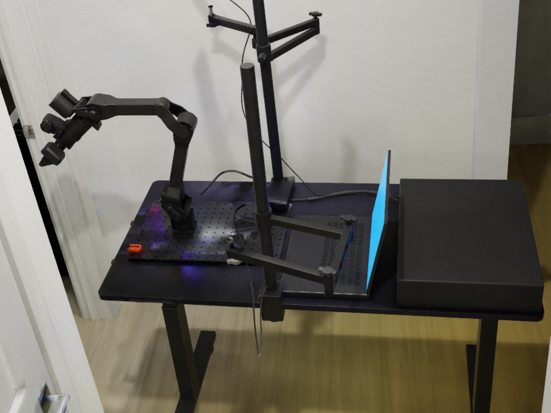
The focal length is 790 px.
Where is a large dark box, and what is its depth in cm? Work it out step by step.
Pixel: (472, 242)
Edges: (397, 242), (536, 246)
Apparent span = sqrt((536 - 397)^2 + (246 - 242)^2) = 139 px
Actual span: about 35.5 cm
Depth = focal length * actual span / apparent span = 790 * 35.5 / 139 = 201.8 cm
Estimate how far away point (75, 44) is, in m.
2.798
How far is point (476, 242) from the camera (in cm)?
210.0
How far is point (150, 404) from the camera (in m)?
2.927
